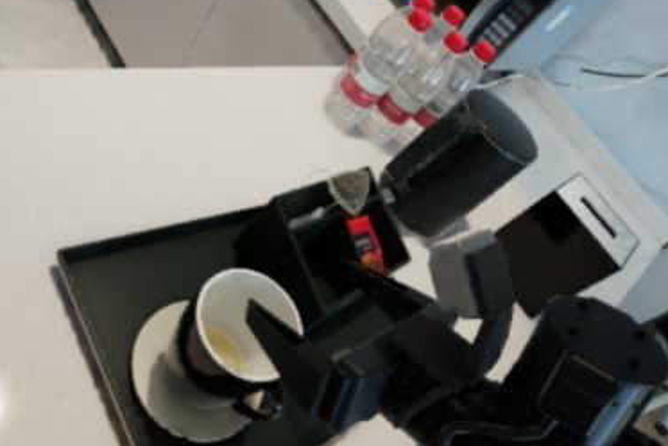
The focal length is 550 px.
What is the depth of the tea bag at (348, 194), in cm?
53.7
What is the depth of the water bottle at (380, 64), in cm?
78.9
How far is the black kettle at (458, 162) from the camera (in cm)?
72.6
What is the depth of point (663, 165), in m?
1.29
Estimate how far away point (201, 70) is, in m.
0.73
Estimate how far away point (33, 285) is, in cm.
43.9
